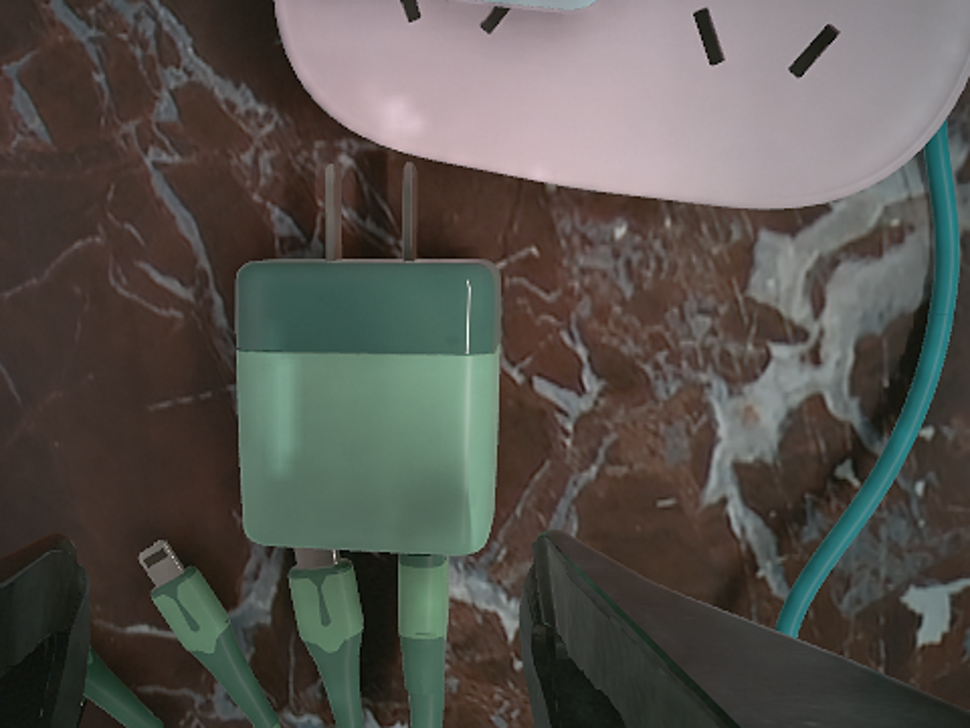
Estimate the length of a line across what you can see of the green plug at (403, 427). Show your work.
True size ≈ 4.1 cm
Edge pixels: (238, 427), (496, 427)
Apparent size = 496 - 238 = 258 px
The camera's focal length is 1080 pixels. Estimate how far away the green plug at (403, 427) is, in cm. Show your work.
Distance from the camera = focal length × true size / apparent size = 1080 × 4.1 / 258 = 17.2 cm
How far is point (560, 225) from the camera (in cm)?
18.4
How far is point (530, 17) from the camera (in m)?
0.150
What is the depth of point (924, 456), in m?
0.180
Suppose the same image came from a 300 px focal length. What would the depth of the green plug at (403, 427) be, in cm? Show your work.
Distance from the camera = focal length × true size / apparent size = 300 × 4.1 / 258 = 4.8 cm
